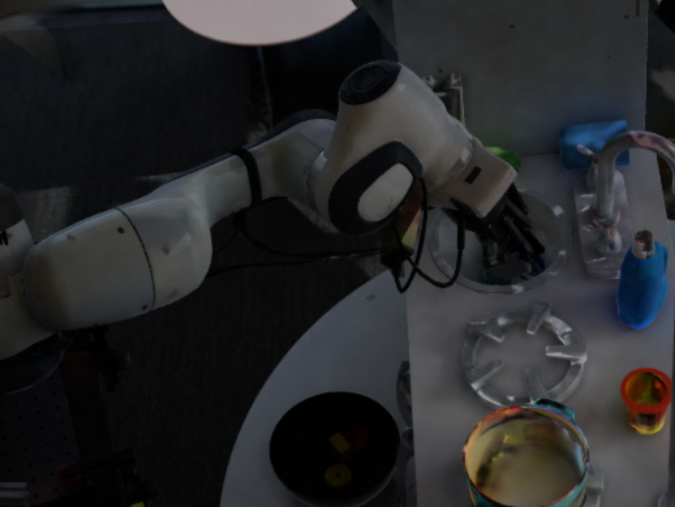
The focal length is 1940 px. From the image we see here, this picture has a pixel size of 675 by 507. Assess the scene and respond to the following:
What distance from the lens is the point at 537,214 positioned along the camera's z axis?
227.2 cm

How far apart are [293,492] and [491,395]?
1.651 ft

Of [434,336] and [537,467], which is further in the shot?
[434,336]

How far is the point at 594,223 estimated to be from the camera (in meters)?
2.199

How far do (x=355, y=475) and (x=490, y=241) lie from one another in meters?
0.544

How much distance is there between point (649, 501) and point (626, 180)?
0.444m

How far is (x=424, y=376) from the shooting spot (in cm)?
211.2

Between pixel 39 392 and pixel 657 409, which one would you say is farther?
pixel 39 392

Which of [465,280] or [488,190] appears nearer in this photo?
[488,190]

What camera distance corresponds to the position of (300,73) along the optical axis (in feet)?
13.138

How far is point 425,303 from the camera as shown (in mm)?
2178

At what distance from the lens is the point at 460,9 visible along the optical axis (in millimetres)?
2130

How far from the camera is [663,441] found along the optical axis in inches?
79.74

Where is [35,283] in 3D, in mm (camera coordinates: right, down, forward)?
(-293, 29, 1900)

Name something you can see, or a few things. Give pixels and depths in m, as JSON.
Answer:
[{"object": "black bowl", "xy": [299, 464], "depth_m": 2.592}, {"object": "blue bottle", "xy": [645, 301], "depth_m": 2.079}, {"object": "orange cup", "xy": [643, 383], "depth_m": 2.032}, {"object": "yellow pot", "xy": [544, 462], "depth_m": 1.990}]

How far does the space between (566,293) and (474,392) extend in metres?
0.171

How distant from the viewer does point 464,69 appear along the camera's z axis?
2.200 m

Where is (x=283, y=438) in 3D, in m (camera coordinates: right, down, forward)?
(-0.072, 0.245, 2.581)
